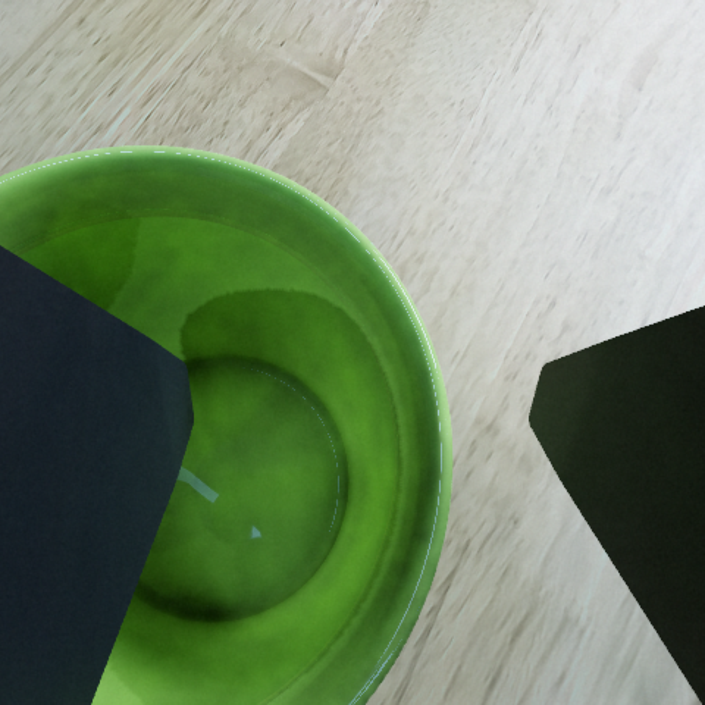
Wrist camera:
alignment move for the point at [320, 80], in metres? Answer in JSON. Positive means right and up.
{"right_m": -0.005, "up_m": 0.034}
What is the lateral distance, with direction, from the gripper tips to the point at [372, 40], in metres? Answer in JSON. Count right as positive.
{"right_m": 0.015}
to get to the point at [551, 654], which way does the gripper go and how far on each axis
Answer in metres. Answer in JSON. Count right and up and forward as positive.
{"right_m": 0.057, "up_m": -0.096, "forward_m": 0.011}
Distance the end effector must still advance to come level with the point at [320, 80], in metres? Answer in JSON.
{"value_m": 0.155}
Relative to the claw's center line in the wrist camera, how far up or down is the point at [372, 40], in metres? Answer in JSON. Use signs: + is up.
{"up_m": 0.046}
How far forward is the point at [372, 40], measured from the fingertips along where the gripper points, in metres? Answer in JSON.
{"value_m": 0.170}
